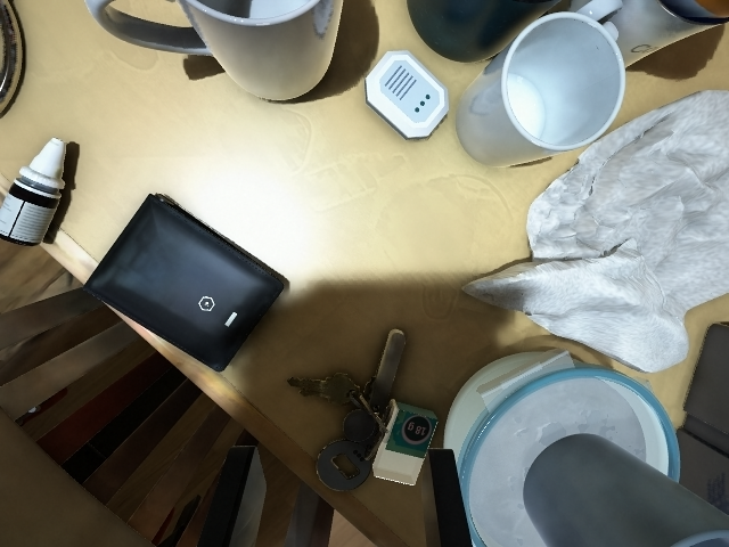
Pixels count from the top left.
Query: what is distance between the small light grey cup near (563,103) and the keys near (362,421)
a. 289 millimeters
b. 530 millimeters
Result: a
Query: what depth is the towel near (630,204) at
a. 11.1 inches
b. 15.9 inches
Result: a
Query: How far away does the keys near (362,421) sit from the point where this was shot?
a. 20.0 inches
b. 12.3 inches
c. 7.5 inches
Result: b
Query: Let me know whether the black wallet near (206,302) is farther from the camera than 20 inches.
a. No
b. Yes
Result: a
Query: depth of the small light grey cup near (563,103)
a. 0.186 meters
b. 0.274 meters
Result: b
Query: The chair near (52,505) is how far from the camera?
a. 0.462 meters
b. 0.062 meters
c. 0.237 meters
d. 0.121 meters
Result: c
